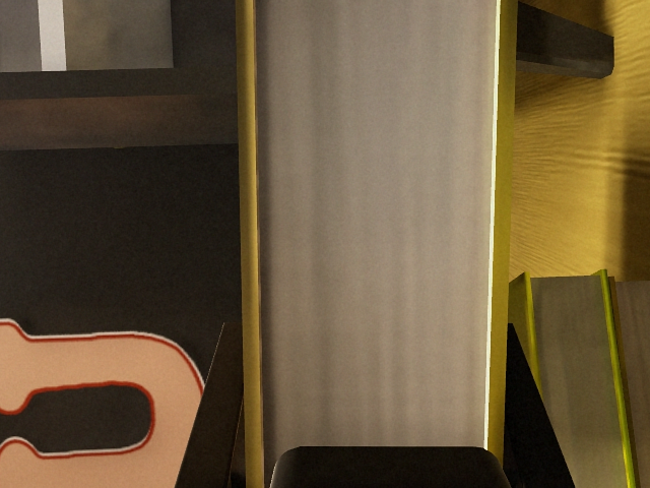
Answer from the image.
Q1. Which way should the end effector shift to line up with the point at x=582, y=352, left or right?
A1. The answer is right.

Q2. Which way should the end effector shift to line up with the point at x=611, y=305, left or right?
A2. The answer is right.

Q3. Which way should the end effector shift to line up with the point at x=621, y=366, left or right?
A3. The answer is right.

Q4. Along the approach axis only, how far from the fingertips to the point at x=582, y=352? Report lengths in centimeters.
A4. About 13 centimeters along the axis.

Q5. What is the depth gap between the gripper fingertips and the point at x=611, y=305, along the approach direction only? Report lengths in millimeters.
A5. Approx. 146 millimeters.

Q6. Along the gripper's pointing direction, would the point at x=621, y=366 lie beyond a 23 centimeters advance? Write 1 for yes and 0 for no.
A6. 0

